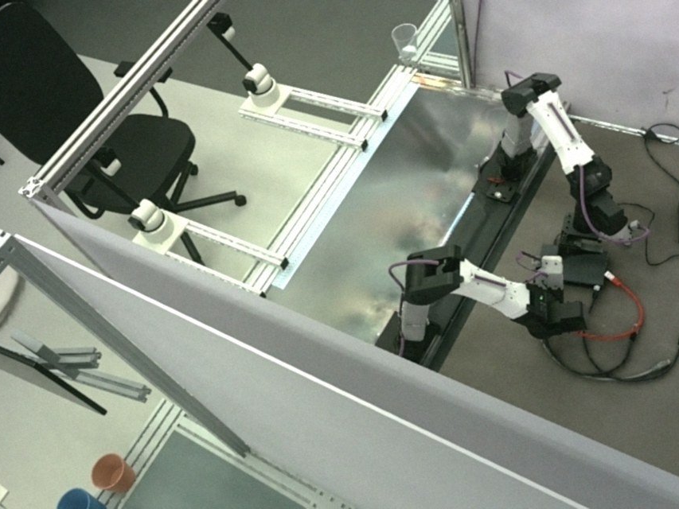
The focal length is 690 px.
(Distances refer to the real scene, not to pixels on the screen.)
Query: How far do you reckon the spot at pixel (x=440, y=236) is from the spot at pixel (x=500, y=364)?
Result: 0.42 m
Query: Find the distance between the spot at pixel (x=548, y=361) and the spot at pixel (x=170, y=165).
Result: 1.74 m
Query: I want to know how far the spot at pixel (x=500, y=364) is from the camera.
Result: 1.65 m
